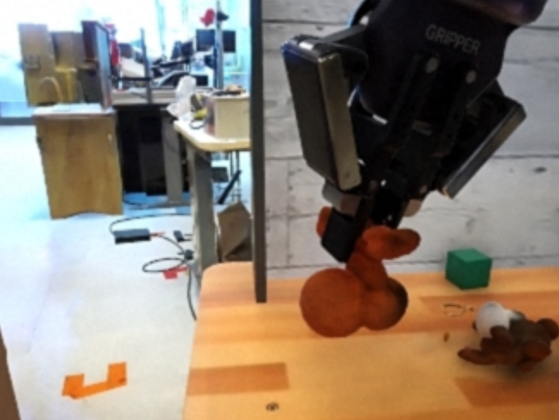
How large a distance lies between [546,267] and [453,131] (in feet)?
1.134

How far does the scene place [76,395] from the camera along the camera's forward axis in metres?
1.192

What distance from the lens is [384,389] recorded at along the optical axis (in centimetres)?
30.0

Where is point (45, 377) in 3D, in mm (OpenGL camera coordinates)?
(-616, -447, -1264)

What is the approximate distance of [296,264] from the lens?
18.41 inches

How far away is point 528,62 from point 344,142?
32.8 centimetres

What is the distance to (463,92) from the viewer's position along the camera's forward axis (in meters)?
0.217

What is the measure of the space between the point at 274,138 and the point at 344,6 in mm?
124

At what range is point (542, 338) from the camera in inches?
12.38

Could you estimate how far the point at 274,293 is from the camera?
1.436ft

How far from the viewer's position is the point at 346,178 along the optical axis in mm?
207

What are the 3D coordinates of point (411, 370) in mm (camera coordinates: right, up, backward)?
(91, -111, -319)

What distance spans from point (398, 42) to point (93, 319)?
1579 millimetres

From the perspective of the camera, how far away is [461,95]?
217 mm
